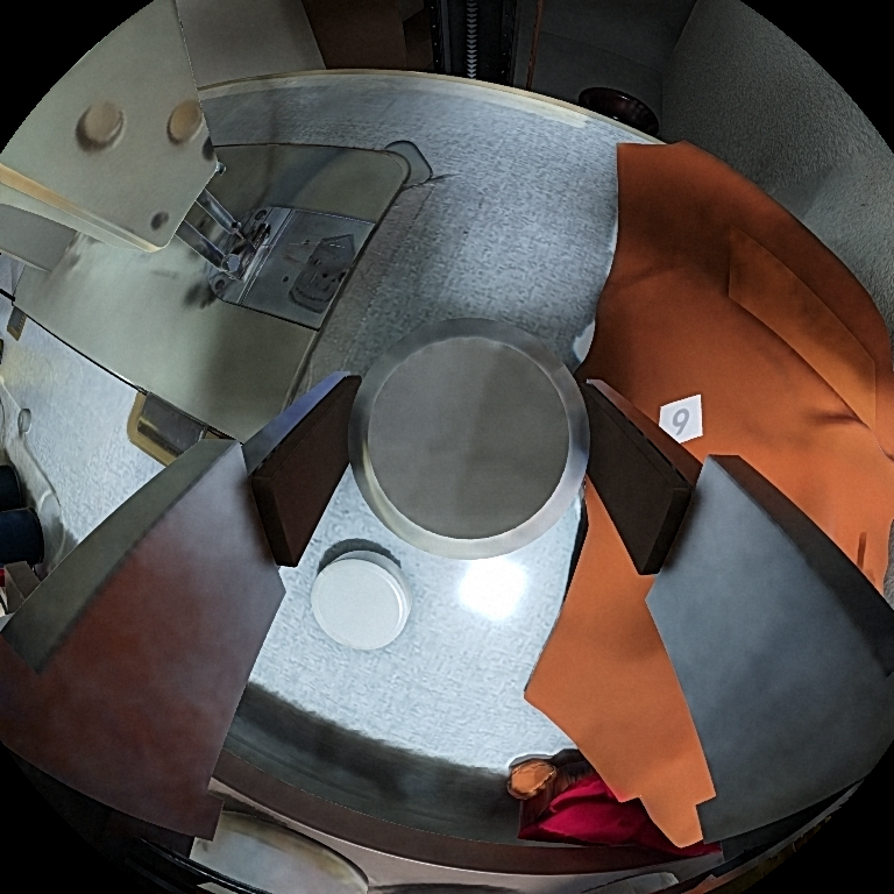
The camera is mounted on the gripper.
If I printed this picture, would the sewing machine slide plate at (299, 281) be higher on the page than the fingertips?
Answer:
yes
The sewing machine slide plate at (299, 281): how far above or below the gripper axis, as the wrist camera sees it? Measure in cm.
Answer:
3.1 centimetres up
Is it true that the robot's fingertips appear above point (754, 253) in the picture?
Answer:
no
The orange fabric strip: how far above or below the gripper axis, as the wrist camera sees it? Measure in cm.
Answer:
3.3 centimetres up
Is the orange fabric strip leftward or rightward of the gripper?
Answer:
right
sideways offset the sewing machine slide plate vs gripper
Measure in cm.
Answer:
8.2 centimetres left
